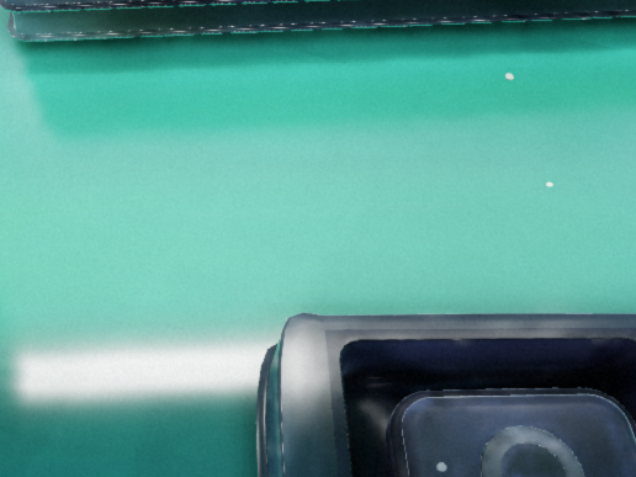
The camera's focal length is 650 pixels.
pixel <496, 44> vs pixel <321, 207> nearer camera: pixel <321, 207>
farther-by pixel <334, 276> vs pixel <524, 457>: 47 mm
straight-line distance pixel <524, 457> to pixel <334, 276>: 68 mm
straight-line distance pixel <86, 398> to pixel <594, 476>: 111 mm
